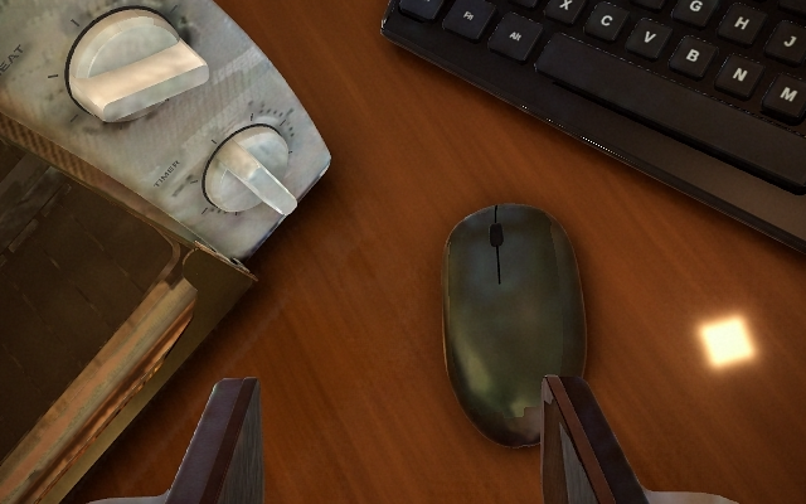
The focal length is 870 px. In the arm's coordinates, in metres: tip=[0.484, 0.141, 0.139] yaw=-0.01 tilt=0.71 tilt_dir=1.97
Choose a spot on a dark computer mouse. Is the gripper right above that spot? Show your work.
Dark computer mouse: at (516, 292)
Where the gripper would land: (580, 502)
Offset right in the picture ~ -0.014 m
Offset up in the picture ~ 0.072 m
Picture right, in the arm's axes = (cos(yaw), sin(yaw)) = (cos(-0.01), sin(-0.01)) = (1.000, -0.010)
Picture up, in the arm's axes = (-sin(yaw), cos(yaw)) = (0.010, 1.000)
Move = offset right * picture right + offset up * picture up = -0.014 * (1.000, -0.010) + 0.072 * (0.010, 1.000) = (-0.013, 0.072) m
New position = tip + move = (0.484, 0.141) + (-0.013, 0.072) = (0.471, 0.213) m
Distance to move = sqrt((-0.013)**2 + 0.072**2) = 0.073 m
Lined up (within 0.02 m)? 0.073 >= 0.02, so no
